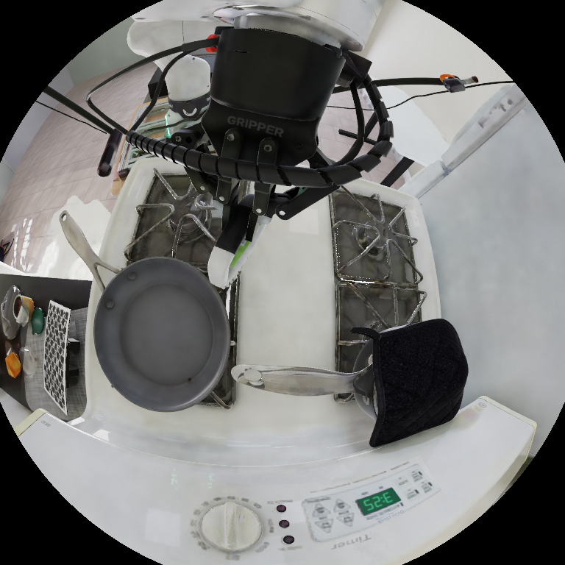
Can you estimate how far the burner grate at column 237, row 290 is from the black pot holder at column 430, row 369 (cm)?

Around 30.3 centimetres

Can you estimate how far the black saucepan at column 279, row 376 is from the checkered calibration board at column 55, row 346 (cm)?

Around 65.3 centimetres

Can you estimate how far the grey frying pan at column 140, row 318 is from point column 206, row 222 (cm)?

Around 21.7 centimetres

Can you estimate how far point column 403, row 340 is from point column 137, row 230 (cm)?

Around 47.4 centimetres

